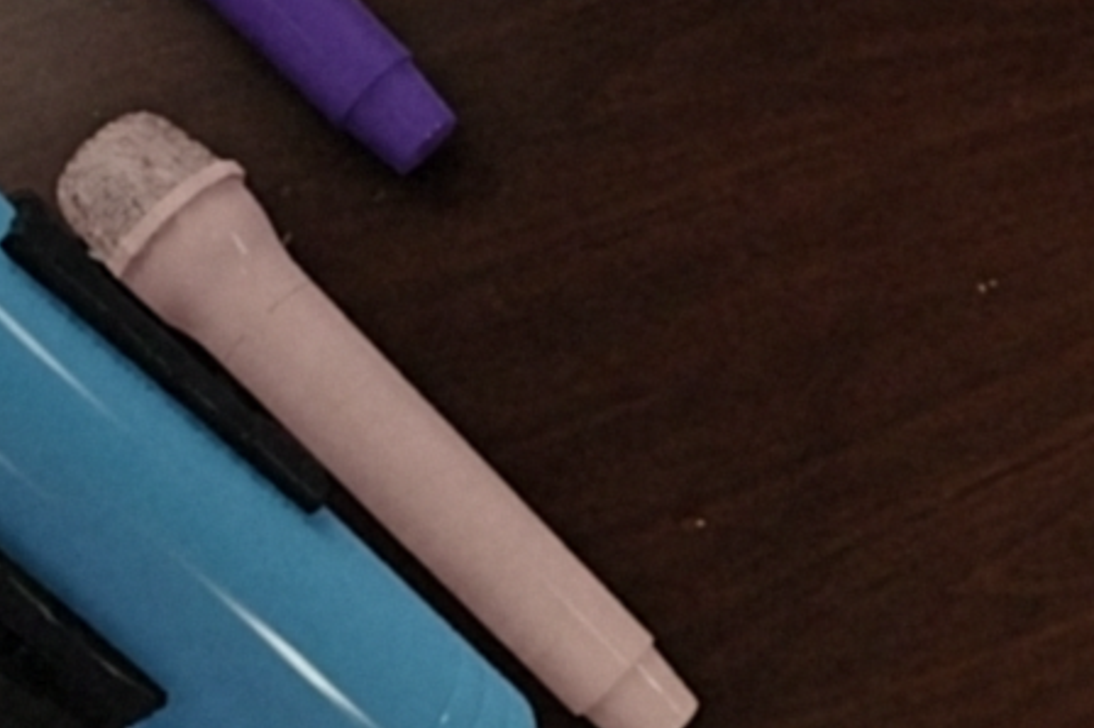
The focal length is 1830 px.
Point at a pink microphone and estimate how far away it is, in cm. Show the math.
Location: (135, 167)
Endpoints: (92, 136), (683, 727)
Apparent size = √((683 − 92)² + (727 − 136)²) = 836 px
Physical size ≈ 23.3 cm
Distance = focal length × physical size ÷ apparent size = 1830 × 23.3 ÷ 836 = 51.0 cm
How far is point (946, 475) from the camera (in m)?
0.584
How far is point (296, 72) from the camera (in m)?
0.548
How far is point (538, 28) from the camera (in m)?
0.592
